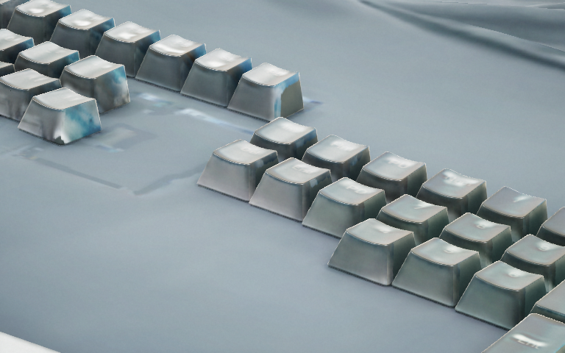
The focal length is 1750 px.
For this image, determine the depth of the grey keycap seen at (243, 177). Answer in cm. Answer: 47.9cm
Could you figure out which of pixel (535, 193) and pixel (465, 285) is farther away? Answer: pixel (535, 193)
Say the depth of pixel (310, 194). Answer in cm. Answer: 47.2cm
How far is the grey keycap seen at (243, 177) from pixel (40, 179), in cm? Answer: 5.6cm
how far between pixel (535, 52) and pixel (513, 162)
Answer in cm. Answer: 8.1cm
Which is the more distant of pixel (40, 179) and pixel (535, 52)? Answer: pixel (535, 52)
